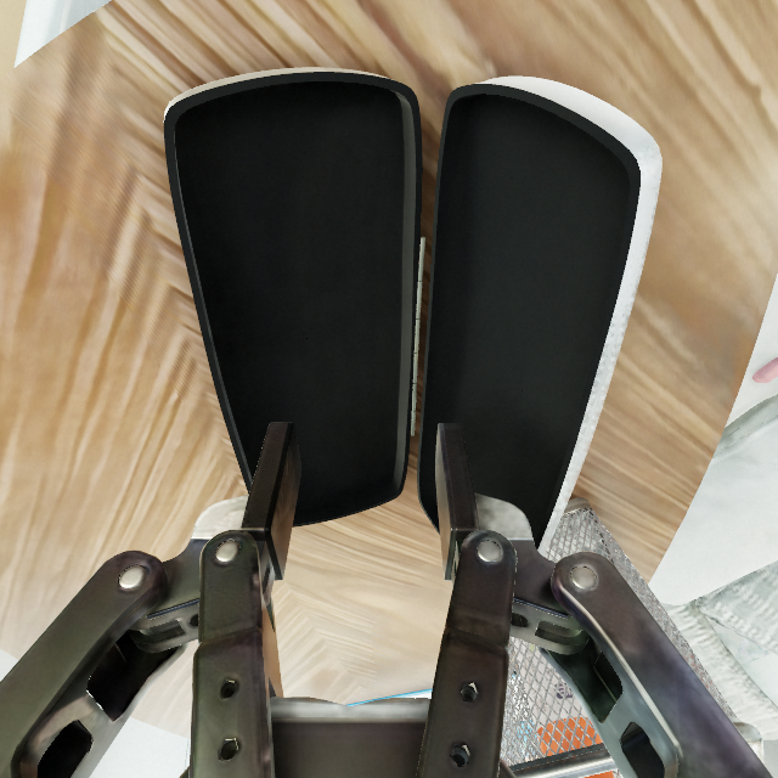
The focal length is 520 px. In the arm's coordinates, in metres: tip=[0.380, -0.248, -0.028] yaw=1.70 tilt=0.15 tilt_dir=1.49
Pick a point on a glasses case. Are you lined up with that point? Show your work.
Glasses case: pixel (272, 269)
Going straight down, the gripper lands at: (355, 359)
Gap right in the picture ≈ -0.022 m
Gap up in the picture ≈ 0.038 m
Picture right, in the arm's axes = (cos(yaw), sin(yaw)) = (cos(1.70), sin(1.70)) = (-0.129, 0.992)
Picture up, in the arm's axes = (-sin(yaw), cos(yaw)) = (-0.992, -0.129)
Move = gap right × picture right + gap up × picture up = -0.022 × (-0.129, 0.992) + 0.038 × (-0.992, -0.129) = (-0.035, -0.027) m
Target = tip + move = (0.380, -0.248) + (-0.035, -0.027) = (0.345, -0.275) m
Length of the move = √((-0.035)² + (-0.027)²) = 0.044 m
Lined up (within 0.02 m)? 0.044 ≥ 0.02, so no
